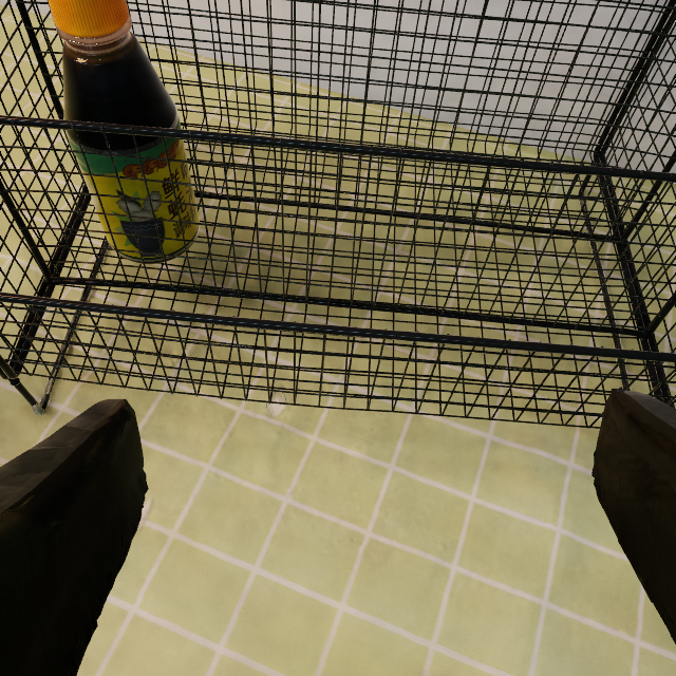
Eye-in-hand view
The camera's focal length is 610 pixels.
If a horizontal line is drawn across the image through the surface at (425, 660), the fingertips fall above it.
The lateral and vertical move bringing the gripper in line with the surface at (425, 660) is 3.5 centimeters right and 19.6 centimeters down.
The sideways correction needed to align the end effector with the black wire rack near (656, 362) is 16.9 centimeters right.
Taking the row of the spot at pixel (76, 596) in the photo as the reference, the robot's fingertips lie above it.
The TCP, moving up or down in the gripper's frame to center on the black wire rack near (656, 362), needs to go 8.8 centimeters down.
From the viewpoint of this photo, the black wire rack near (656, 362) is 34.2 centimeters away.
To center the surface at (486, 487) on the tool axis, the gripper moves 7.5 centimeters right and 15.2 centimeters down.
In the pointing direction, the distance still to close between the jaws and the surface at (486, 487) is 17.7 centimeters.
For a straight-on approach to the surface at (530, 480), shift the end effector 10.0 centimeters right and 14.9 centimeters down.
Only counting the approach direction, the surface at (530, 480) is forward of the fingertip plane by 18.1 centimeters.
